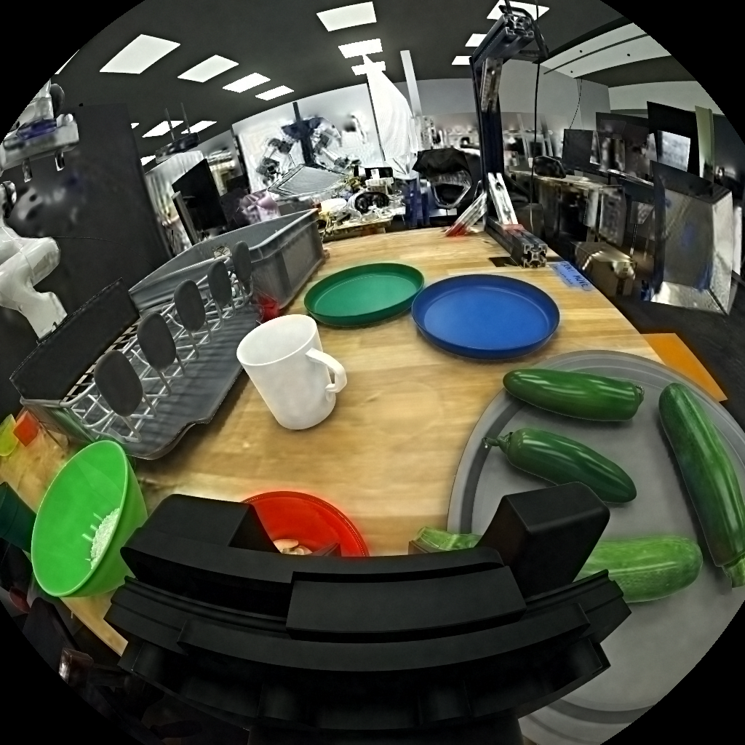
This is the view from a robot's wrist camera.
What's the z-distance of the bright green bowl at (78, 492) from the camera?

0.187m

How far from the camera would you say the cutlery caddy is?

0.406m

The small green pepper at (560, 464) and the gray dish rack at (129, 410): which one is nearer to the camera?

The small green pepper

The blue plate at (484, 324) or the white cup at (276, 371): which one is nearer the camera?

The white cup

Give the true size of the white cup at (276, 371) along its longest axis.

0.106m

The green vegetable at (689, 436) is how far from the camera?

0.136m

